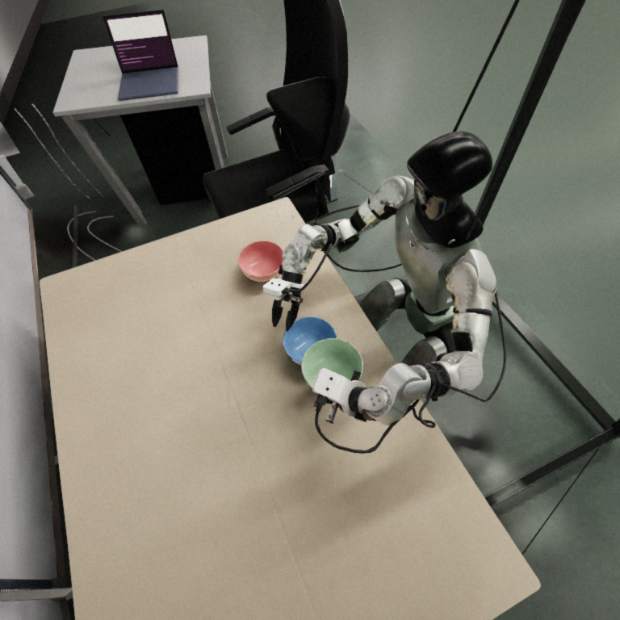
Query: Distance to the laptop at (140, 40) exceeds distance to the pink bowl at (262, 266) by how much? Answer in centimeters.
Result: ~67.8 cm
Query: Can you tell if the spot at pixel (270, 408) is closer to the camera than the spot at pixel (526, 400)? Yes or no?
Result: yes
Query: Tell me the distance from the viewpoint to the spot at pixel (19, 366). Answer in centimeters.
Result: ~119.2 cm
Query: The spot at pixel (504, 303) is how far from the camera? Answer in centimeters.
Result: ~185.1 cm
